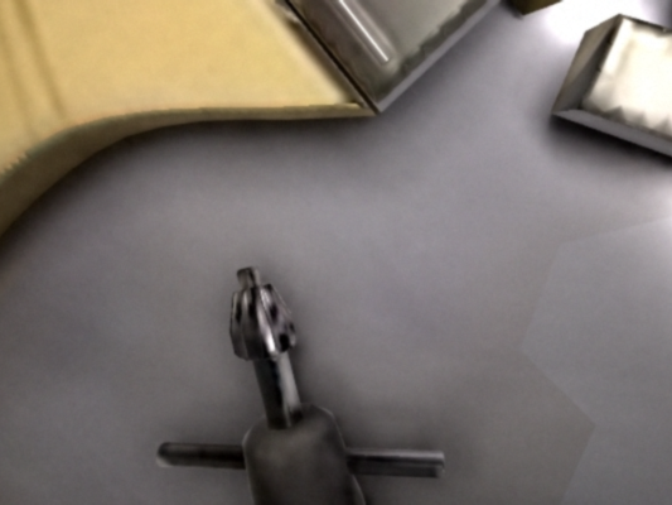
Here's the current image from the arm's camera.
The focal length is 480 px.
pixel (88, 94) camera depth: 7 centimeters
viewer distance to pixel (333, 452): 8 centimeters
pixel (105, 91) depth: 6 centimeters
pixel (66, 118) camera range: 7 centimeters
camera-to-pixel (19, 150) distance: 7 centimeters
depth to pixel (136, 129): 8 centimeters
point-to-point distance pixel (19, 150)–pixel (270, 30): 4 centimeters
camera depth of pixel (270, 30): 6 centimeters
